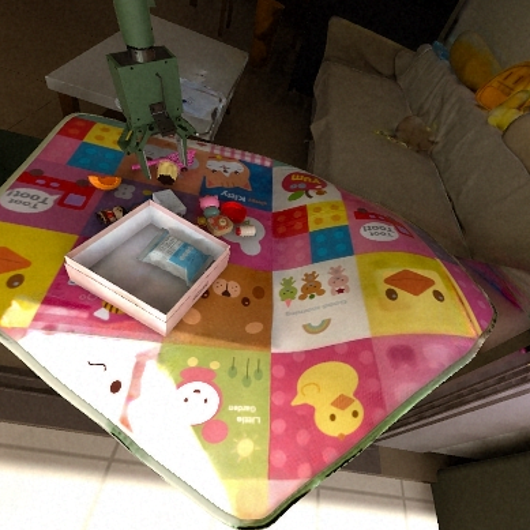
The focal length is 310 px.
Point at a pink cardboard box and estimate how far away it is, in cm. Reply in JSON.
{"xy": [109, 274], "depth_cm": 57.2}
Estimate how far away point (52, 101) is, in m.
1.605
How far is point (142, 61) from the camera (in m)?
0.454
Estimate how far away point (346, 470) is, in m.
0.979
